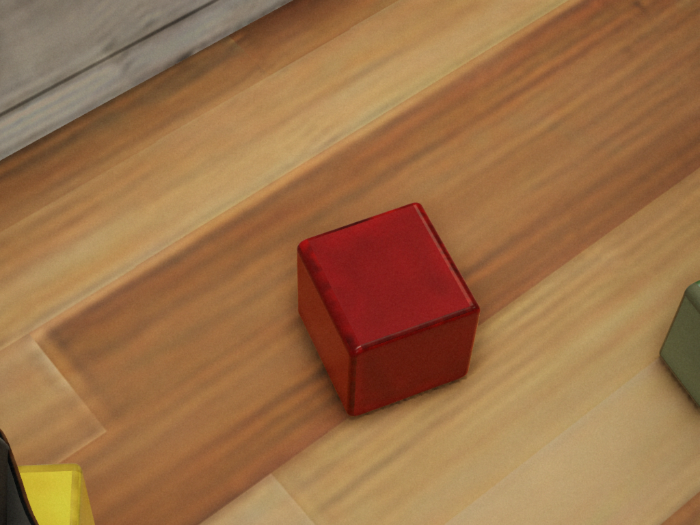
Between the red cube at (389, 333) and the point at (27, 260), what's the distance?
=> The real-world distance between the red cube at (389, 333) and the point at (27, 260) is approximately 9 cm.
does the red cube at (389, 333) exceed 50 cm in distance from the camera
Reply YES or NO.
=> NO
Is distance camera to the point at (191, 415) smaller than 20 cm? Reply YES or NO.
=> NO
